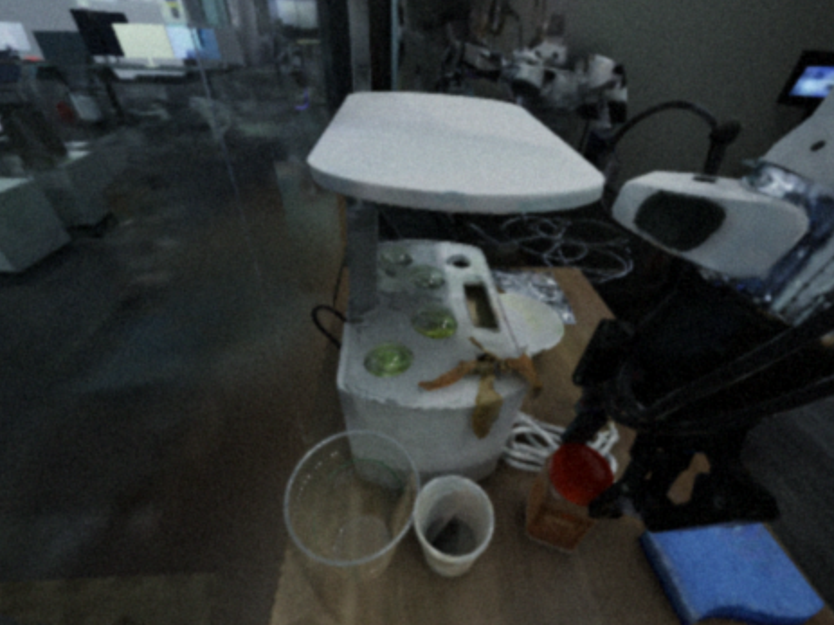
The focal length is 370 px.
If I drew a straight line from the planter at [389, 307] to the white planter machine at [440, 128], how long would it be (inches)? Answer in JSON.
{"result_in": 6.7}
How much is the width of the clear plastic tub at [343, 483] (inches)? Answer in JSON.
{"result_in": 3.7}
